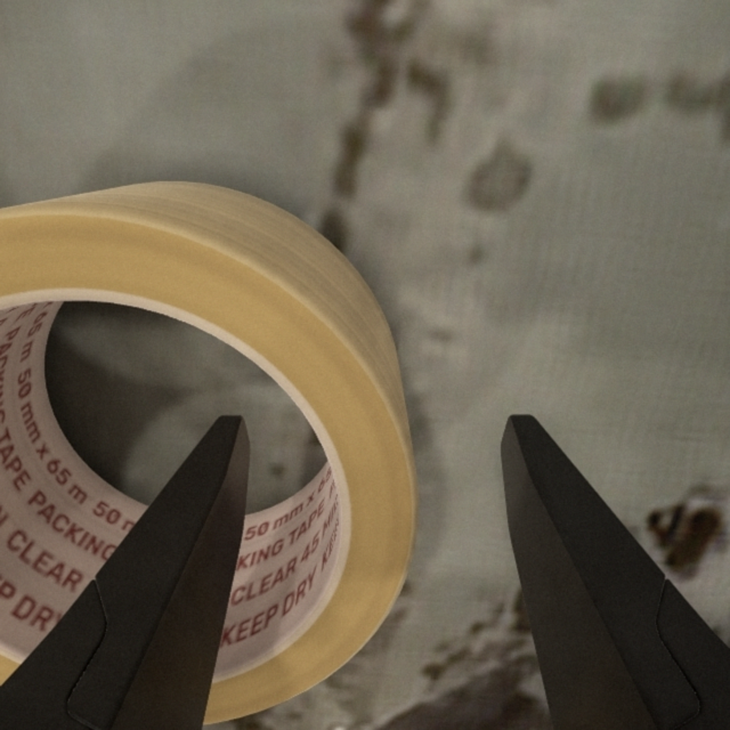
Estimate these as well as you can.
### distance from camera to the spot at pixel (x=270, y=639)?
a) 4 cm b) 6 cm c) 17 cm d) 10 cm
d) 10 cm

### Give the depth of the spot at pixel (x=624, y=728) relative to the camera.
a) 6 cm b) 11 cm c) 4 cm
a) 6 cm

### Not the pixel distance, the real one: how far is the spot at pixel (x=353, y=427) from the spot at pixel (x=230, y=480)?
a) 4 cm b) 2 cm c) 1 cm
b) 2 cm

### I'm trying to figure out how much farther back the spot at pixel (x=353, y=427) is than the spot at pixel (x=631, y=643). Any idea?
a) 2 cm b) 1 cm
a) 2 cm

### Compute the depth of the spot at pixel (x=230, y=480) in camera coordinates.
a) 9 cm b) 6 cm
a) 9 cm

